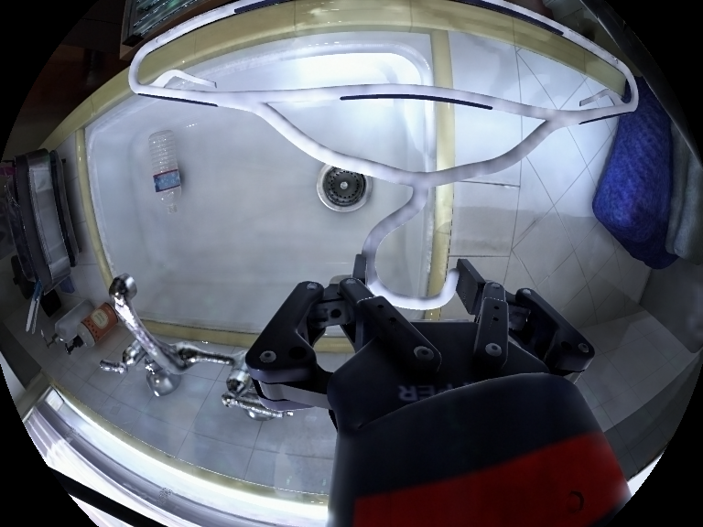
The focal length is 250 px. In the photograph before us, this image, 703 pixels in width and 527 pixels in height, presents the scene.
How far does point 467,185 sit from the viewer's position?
0.997 feet

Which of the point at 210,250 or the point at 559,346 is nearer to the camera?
the point at 559,346

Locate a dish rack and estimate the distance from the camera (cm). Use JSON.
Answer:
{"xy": [70, 251], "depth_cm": 34.4}

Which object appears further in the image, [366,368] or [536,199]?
[536,199]

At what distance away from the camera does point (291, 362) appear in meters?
0.07

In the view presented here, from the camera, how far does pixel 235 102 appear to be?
0.12 meters

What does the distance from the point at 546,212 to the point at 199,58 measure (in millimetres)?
585

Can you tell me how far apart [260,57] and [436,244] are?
14.97 inches

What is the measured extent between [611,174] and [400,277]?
0.45m

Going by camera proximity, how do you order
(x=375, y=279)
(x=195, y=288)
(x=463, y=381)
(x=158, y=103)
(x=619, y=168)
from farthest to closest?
(x=195, y=288), (x=158, y=103), (x=619, y=168), (x=375, y=279), (x=463, y=381)

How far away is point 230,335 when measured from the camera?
17.37 inches

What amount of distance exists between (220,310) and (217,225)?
196 millimetres

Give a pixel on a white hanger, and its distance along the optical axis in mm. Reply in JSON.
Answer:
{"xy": [557, 118], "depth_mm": 106}

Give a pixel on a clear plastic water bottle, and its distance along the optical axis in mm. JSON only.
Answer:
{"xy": [166, 186], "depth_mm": 427}

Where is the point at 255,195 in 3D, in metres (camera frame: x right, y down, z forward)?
(-0.204, -0.145, 0.497)

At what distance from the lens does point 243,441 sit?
25.7 cm

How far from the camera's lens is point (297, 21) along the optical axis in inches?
8.54

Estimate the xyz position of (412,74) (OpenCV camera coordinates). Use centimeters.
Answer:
(9.1, -28.1, 29.4)

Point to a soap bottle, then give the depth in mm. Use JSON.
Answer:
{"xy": [110, 317], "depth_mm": 416}

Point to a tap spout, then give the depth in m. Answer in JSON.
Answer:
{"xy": [124, 294], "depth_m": 0.170}

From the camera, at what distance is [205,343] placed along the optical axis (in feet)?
1.45

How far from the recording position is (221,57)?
253mm
